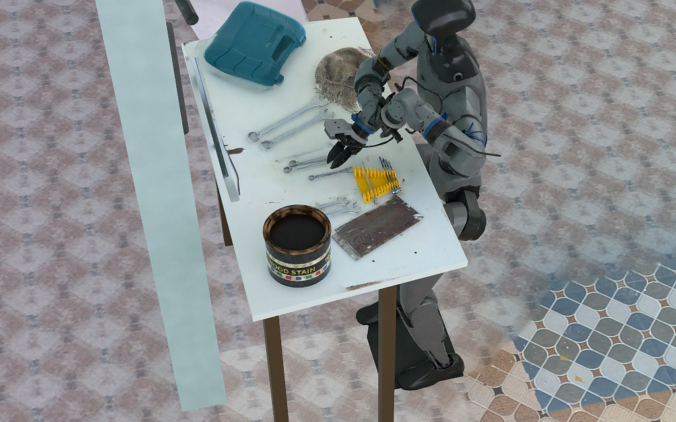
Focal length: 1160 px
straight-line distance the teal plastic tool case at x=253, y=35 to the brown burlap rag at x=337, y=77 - 0.26 meters
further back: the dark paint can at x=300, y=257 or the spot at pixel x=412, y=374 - the spot at pixel x=412, y=374
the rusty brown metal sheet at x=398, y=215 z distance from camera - 2.78 meters
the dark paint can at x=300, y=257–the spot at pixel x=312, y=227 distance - 0.10 meters
